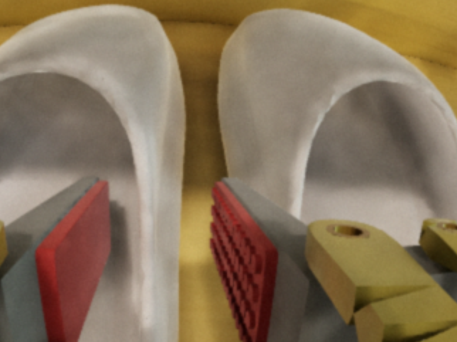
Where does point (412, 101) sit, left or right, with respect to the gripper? From what I can see, right.
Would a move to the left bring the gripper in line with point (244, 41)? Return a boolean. False
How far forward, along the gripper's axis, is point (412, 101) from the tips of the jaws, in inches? Still 2.1 inches.
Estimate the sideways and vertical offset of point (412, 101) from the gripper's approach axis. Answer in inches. Move 4.8 inches to the right and 1.7 inches up.
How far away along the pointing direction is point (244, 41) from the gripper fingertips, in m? Point (244, 41): 0.066 meters.
